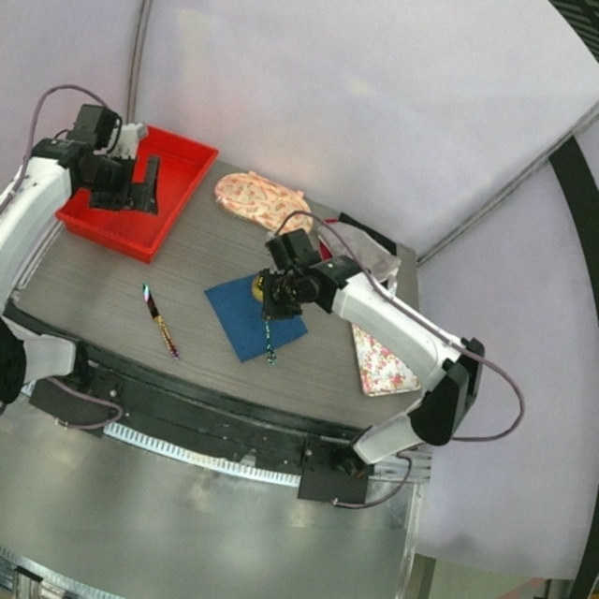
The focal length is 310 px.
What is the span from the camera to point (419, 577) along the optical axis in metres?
1.214

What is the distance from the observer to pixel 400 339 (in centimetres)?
36.8

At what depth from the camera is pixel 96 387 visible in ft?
1.661

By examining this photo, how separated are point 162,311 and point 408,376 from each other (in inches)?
27.32

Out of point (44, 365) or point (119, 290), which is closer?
point (44, 365)

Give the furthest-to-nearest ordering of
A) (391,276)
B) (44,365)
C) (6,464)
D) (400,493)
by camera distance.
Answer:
1. (391,276)
2. (400,493)
3. (6,464)
4. (44,365)

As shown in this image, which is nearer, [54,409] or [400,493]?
[54,409]

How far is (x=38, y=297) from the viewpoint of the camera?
0.527 meters

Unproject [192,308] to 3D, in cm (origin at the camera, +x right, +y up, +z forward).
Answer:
(-24.9, -2.1, 68.4)

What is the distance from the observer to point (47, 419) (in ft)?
1.435

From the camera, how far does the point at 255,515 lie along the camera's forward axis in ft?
1.738

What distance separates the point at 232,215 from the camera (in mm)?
848

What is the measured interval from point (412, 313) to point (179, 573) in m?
0.655

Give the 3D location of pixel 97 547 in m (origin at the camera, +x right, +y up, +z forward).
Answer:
(-0.393, -0.484, 0.365)

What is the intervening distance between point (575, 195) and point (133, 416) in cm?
115.3

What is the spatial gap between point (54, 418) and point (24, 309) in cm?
26.1

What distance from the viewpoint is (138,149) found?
816 mm
